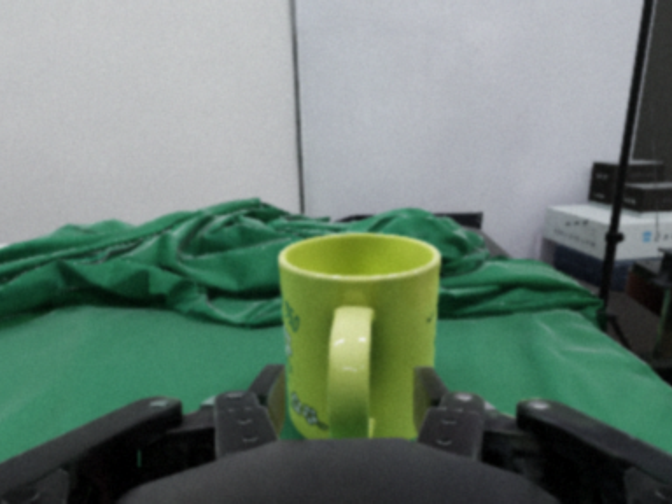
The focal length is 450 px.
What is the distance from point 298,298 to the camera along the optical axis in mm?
215

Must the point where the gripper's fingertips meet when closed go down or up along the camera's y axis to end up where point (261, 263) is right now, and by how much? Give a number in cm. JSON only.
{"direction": "up", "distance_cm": 4.1}

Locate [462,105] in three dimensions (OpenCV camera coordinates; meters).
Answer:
(0.426, -0.490, 1.488)

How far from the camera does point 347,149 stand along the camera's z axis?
1.482 meters

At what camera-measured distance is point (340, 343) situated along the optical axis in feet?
0.588

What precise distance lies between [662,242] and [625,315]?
25.4cm

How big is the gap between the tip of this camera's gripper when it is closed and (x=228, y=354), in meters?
0.182

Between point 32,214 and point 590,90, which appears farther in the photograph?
point 590,90

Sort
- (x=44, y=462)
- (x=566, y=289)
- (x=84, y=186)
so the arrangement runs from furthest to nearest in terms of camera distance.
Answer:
(x=84, y=186) → (x=566, y=289) → (x=44, y=462)

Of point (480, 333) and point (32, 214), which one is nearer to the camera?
point (480, 333)

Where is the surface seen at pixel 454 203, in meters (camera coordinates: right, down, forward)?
(0.420, -0.171, 1.577)

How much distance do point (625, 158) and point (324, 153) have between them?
2.795ft

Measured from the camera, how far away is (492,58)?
1.458 m

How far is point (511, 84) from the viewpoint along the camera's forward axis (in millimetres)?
1489

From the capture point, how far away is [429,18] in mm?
1403

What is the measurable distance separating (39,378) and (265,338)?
0.486 ft

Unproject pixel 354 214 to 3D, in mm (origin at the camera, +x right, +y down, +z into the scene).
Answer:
(64, -130, 1544)

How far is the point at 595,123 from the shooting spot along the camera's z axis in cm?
156.0

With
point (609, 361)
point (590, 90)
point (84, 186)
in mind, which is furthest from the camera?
point (590, 90)

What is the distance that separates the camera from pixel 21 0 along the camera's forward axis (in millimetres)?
1270

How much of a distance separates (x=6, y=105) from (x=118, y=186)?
364 mm

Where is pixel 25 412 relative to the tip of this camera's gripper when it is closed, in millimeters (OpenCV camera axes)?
(-181, 39, 91)

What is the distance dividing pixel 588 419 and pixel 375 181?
4.746ft

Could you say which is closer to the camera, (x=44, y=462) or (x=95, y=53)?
(x=44, y=462)

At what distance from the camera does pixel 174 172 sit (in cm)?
143.9

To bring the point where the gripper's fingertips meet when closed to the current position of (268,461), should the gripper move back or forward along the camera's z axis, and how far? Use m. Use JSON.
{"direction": "back", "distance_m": 0.134}

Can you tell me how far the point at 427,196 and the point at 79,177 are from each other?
1124 mm
